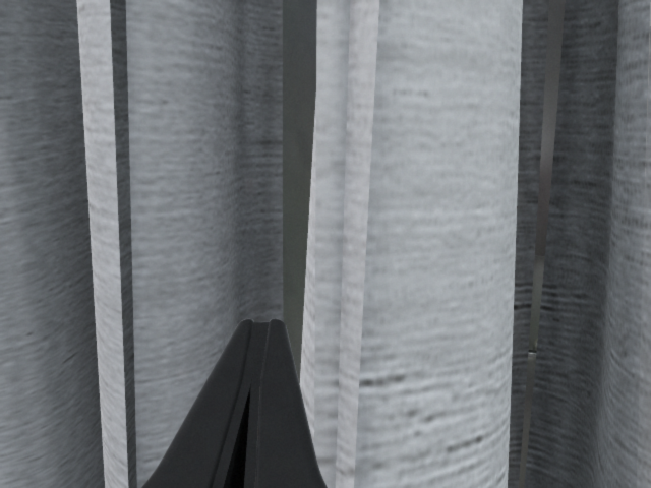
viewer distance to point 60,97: 312 mm.
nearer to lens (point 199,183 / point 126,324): Point 199,183.
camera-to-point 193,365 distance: 228 mm.
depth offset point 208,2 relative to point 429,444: 62 mm.
